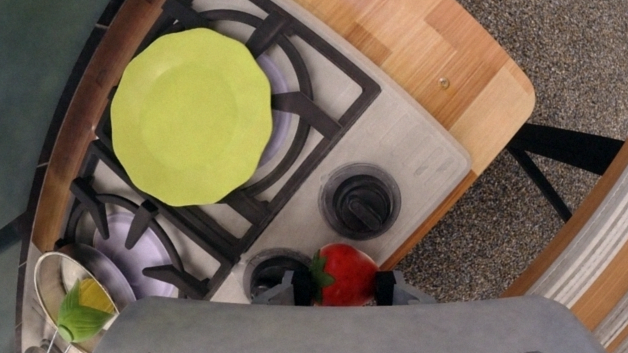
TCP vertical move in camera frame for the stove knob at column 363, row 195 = up
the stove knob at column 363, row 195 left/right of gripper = right
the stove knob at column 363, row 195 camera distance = 0.18 m
